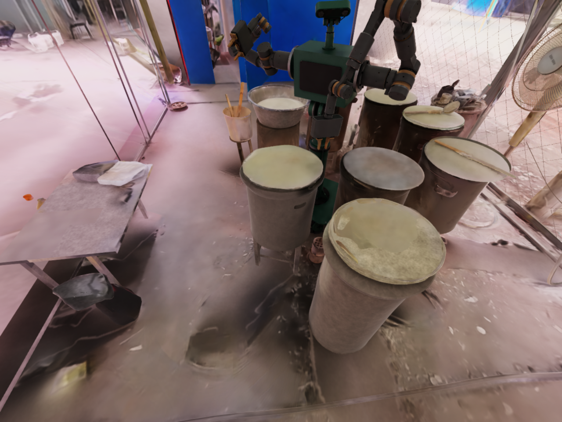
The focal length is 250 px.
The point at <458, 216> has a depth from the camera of 1.46 meters.
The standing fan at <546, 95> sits 1.45 meters from the camera.
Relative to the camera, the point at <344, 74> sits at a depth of 1.01 meters.
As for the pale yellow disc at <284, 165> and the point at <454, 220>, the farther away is the point at <454, 220>.
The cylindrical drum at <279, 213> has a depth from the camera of 1.25 meters.
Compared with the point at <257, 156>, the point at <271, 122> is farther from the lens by 0.87 meters.
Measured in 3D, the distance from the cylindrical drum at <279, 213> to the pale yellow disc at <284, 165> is 0.24 meters.
